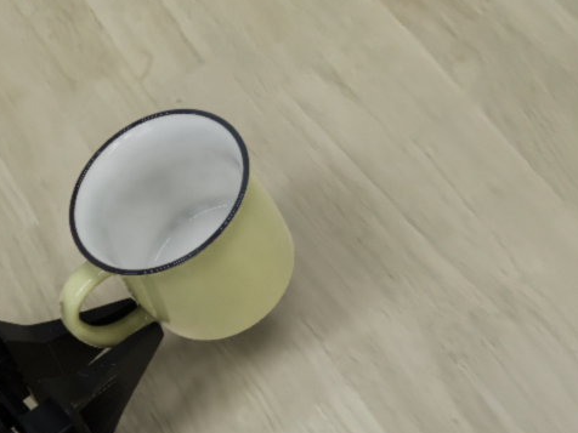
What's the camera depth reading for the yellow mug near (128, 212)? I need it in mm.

673 mm.

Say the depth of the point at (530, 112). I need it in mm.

739 mm.

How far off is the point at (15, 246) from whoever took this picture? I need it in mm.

784 mm.

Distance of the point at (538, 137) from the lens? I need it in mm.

730 mm.

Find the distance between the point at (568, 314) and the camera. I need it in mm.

675 mm.

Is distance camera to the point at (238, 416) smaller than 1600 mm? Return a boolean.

True

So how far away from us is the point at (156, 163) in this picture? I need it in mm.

667 mm.

